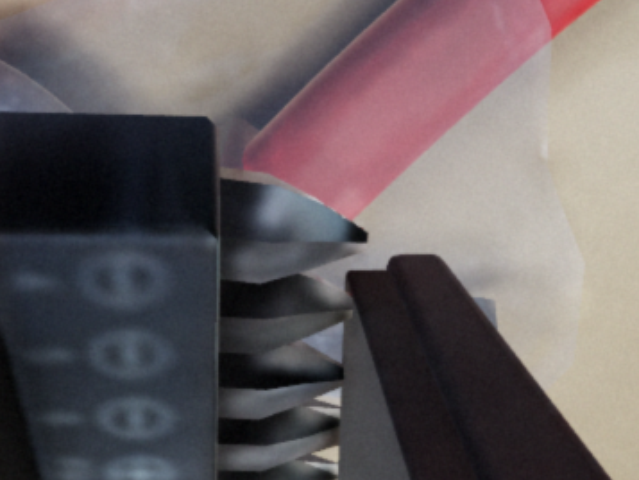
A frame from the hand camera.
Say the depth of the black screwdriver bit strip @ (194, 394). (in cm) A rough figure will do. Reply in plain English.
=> Its depth is about 6 cm.
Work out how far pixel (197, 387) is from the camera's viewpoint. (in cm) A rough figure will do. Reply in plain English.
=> Around 6 cm.
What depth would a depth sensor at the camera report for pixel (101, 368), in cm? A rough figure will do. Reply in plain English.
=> Pixel (101, 368) sits about 6 cm away.
